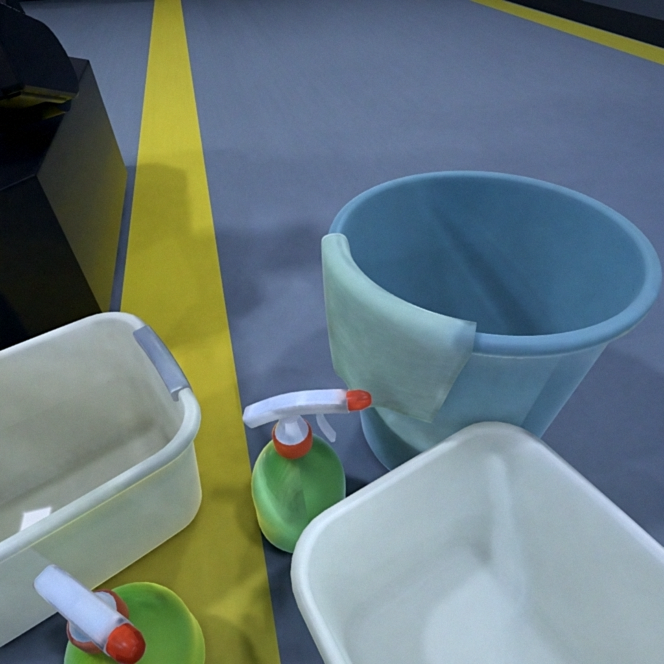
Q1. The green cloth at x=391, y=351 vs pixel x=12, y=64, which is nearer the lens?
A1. The green cloth at x=391, y=351

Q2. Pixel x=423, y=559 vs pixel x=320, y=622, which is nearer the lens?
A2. Pixel x=320, y=622

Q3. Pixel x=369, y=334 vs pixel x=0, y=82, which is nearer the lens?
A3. Pixel x=369, y=334

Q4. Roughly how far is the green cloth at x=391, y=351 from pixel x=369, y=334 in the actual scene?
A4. 0.019 m

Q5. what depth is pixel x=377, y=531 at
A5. 0.339 m

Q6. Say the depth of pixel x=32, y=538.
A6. 0.299 m

